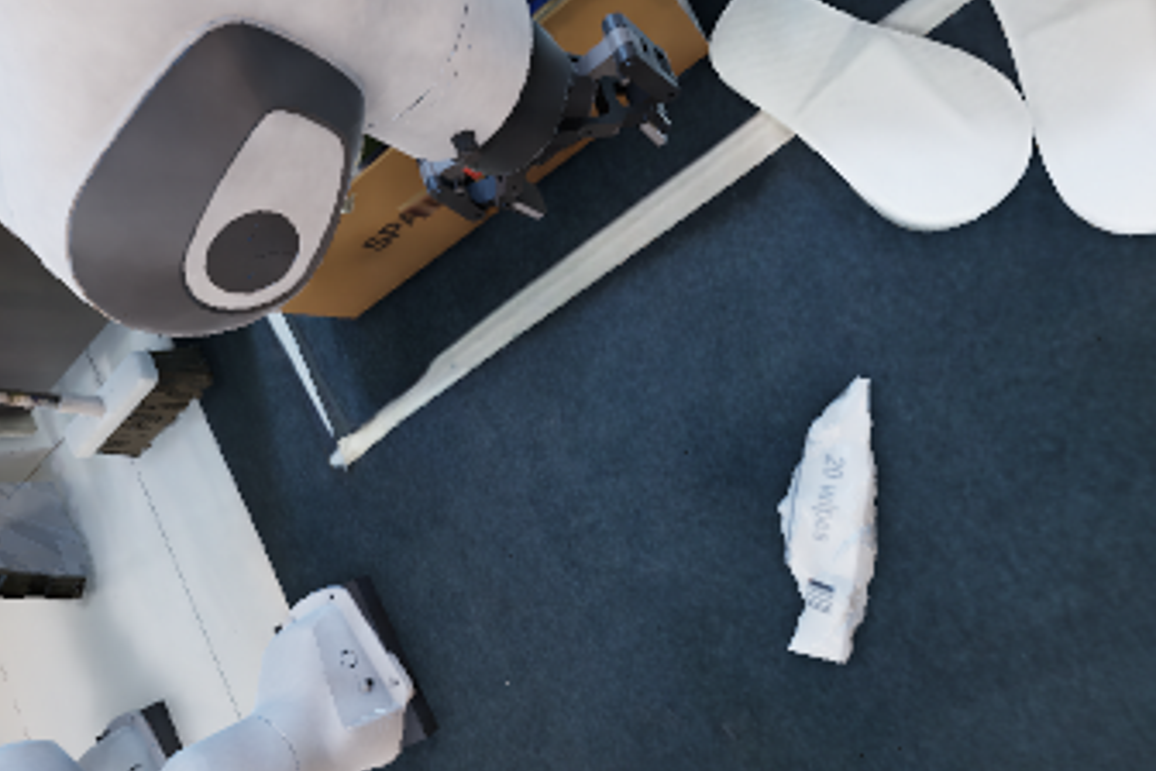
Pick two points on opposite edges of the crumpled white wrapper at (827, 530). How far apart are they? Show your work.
Physical size ≈ 21.2 cm
Edge pixels: (827, 410), (827, 657)
Size in pixels = 657 - 410 = 247 px
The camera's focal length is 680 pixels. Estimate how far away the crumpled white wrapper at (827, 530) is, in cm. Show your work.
Distance from the camera = focal length * physical size / size in pixels = 680 * 21.2 / 247 = 58.4 cm
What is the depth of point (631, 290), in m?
0.65
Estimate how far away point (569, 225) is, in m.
0.67
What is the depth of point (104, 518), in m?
1.08
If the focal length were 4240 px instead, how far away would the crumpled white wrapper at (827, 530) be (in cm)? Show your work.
Distance from the camera = focal length * physical size / size in pixels = 4240 * 21.2 / 247 = 363.9 cm
